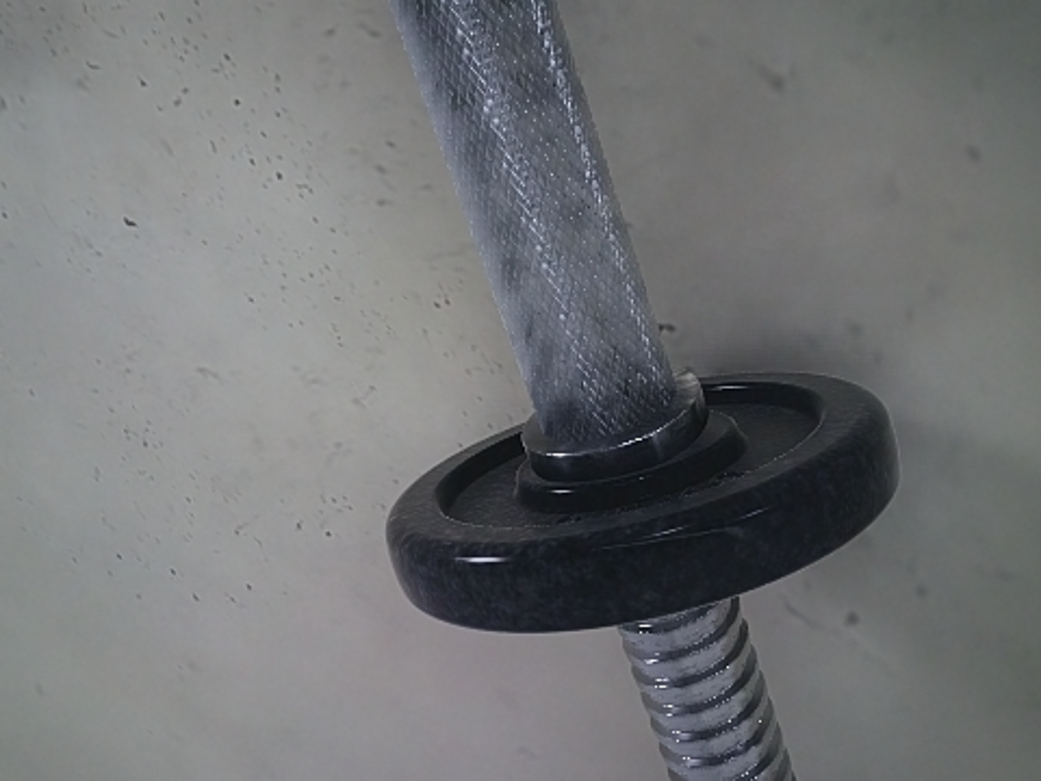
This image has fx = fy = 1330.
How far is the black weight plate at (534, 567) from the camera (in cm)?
22.2
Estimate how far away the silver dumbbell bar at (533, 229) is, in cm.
22.3
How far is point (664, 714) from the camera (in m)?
0.256
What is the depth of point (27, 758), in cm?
49.3
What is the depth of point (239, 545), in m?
0.382
